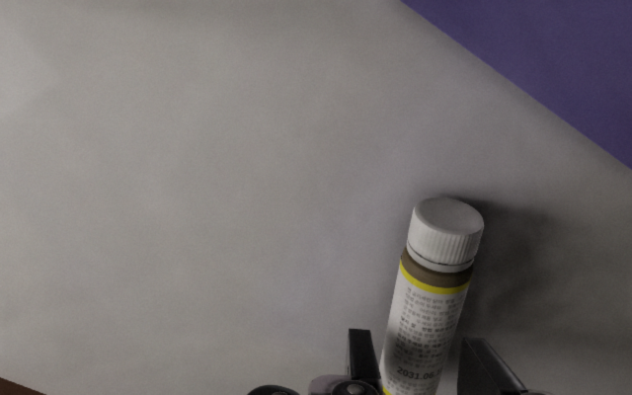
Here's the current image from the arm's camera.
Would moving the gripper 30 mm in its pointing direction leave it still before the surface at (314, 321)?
nope
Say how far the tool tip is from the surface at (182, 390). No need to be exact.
I'd put it at 0.11 m.
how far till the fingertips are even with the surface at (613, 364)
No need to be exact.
Roughly 0.02 m.
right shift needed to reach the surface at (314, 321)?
nope
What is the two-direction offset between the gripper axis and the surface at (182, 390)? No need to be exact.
It's 0.09 m to the left and 0.03 m down.
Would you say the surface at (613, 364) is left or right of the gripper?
Easy: right.
